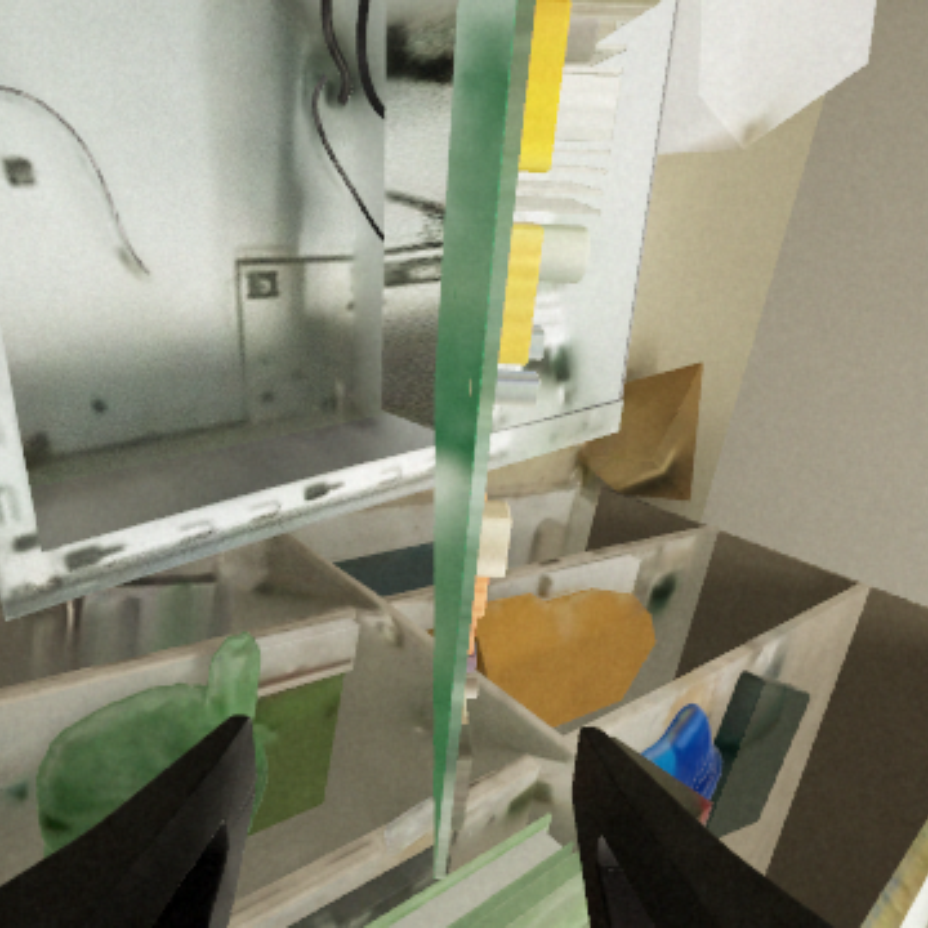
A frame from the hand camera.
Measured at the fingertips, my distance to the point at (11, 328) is 28.8 centimetres.
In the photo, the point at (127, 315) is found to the left of the gripper.
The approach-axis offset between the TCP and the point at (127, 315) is 25.0 centimetres.
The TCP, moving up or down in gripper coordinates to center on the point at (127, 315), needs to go 2.9 centimetres up.
